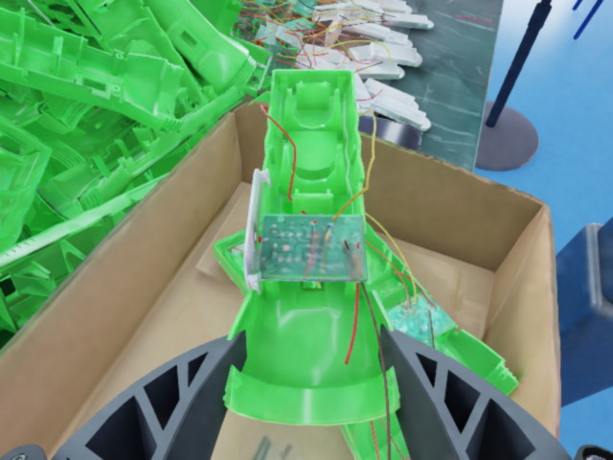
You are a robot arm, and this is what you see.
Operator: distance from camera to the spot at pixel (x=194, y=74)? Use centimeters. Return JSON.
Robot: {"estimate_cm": 32.2}
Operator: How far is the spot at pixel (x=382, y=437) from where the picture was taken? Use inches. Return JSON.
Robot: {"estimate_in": 9.0}
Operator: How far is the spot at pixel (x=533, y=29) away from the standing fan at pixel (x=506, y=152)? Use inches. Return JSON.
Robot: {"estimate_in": 14.8}
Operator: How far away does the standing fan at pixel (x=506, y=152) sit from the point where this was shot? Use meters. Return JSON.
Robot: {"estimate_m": 1.355}
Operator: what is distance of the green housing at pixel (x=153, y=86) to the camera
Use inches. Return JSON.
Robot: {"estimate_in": 11.3}
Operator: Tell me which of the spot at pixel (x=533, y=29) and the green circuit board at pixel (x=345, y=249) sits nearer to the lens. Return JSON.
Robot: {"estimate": "green circuit board at pixel (x=345, y=249)"}
